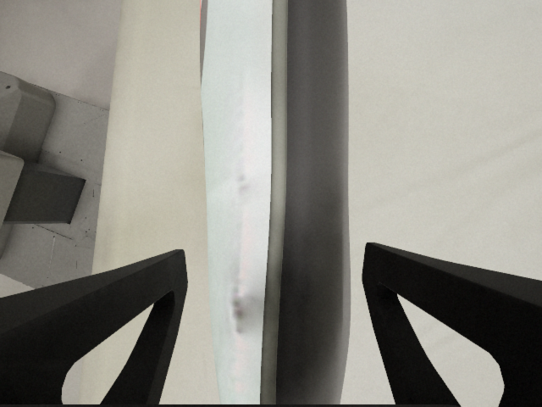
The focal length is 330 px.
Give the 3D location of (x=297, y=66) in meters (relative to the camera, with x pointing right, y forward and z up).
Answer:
(0.009, 0.113, 0.047)

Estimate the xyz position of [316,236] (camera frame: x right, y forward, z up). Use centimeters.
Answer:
(1.6, 12.0, -1.2)

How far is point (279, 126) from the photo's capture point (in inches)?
4.27

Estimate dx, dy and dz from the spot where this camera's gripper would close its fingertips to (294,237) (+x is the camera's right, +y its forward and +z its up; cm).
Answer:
(0.7, 0.5, 0.8)

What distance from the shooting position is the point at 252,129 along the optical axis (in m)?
0.12

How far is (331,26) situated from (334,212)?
7.3 cm

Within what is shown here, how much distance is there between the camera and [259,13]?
0.11m

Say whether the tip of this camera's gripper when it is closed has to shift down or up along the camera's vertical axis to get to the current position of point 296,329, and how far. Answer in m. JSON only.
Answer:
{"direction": "down", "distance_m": 0.024}

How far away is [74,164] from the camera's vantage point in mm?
859

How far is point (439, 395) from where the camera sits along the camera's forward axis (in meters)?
0.08

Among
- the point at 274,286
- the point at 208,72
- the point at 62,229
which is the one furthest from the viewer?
the point at 62,229

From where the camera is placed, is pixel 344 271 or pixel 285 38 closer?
pixel 285 38

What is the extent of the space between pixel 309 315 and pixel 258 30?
3.99 inches

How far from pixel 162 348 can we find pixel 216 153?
77mm

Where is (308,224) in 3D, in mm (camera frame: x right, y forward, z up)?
(13, 116, -7)

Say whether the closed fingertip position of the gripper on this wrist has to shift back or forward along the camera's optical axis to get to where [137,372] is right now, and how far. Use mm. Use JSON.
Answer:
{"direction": "back", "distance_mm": 26}

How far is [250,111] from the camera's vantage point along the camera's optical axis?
0.378 feet

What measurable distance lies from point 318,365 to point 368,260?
0.06 meters

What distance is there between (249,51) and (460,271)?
95mm

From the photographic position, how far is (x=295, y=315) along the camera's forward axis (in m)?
0.11

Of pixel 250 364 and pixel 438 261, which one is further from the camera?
pixel 250 364

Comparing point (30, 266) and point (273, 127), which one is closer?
point (273, 127)

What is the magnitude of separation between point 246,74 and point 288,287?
76mm

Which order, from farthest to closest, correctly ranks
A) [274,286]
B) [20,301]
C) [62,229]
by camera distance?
1. [62,229]
2. [274,286]
3. [20,301]

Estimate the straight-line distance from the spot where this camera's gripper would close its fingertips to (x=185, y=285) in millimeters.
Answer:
30

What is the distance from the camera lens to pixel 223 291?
126mm

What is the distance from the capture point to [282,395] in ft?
0.38
